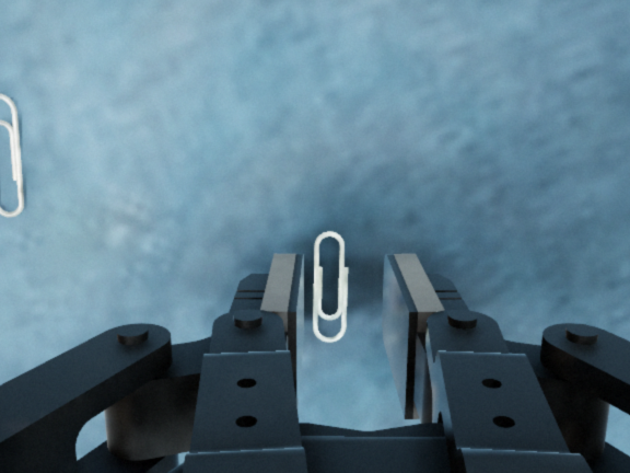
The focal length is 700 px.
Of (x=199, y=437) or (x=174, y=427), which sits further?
(x=174, y=427)

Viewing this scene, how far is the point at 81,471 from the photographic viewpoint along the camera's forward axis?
111 mm

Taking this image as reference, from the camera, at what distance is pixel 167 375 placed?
0.366ft

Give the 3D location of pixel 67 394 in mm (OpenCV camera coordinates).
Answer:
(-34, 22, 96)

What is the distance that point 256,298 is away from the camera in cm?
14.3

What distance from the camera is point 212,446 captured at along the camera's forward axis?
7.5 cm

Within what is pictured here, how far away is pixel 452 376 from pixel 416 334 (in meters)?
0.037

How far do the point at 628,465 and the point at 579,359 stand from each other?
2.2 centimetres

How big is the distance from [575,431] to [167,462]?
67 millimetres

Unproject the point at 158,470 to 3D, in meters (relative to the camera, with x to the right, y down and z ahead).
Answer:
(-0.026, 0.038, 0.114)

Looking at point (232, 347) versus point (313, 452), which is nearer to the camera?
point (313, 452)

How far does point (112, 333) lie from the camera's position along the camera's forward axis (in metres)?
0.115

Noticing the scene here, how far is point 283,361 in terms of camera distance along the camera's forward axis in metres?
0.094

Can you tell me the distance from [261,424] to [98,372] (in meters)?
0.034

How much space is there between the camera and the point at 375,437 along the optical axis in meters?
0.088

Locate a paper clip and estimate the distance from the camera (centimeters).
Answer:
[342,286], 16.9 centimeters

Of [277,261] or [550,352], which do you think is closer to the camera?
[550,352]

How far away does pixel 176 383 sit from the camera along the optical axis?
0.365 ft
